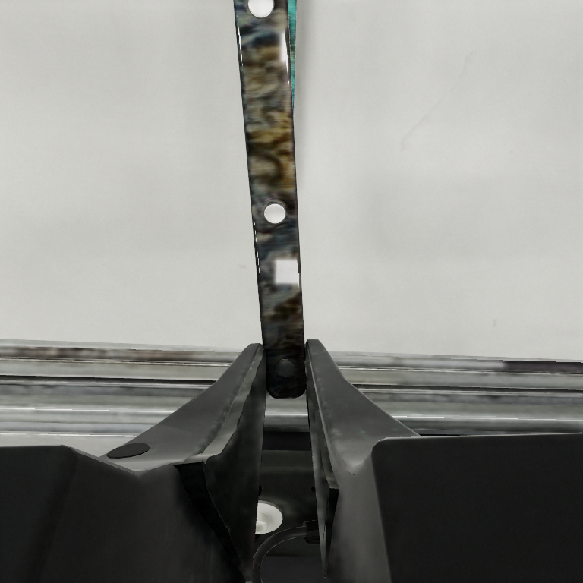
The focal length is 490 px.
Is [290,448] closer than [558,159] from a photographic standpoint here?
No

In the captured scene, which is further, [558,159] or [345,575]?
[558,159]

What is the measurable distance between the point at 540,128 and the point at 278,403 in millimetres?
172

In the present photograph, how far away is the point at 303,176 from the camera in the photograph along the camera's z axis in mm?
190

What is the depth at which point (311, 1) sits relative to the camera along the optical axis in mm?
161

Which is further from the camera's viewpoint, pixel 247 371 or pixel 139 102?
pixel 139 102

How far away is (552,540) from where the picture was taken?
0.030 m

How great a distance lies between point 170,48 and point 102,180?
2.18 inches

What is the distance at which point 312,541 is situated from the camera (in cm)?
26.4

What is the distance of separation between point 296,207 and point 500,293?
135mm

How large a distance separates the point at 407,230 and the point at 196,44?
0.106 meters

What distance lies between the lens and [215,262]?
0.682 ft

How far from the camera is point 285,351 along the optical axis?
0.141 meters

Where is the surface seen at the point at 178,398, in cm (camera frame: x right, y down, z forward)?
(-5.9, 5.6, 25.6)

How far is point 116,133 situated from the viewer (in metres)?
0.180

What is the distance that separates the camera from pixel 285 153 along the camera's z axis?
0.119m

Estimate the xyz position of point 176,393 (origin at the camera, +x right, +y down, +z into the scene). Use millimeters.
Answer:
(-63, 56, 270)
